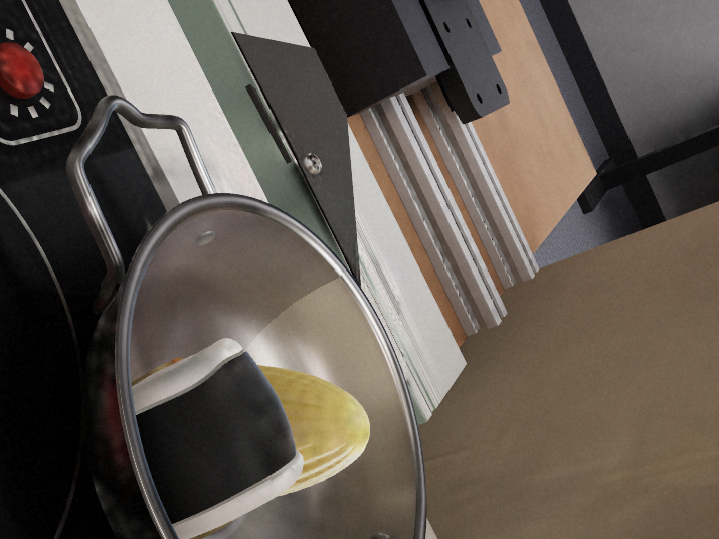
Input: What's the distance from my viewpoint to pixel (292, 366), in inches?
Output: 8.8
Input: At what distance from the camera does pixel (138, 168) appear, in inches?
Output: 8.5
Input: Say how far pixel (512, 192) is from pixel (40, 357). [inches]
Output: 19.4
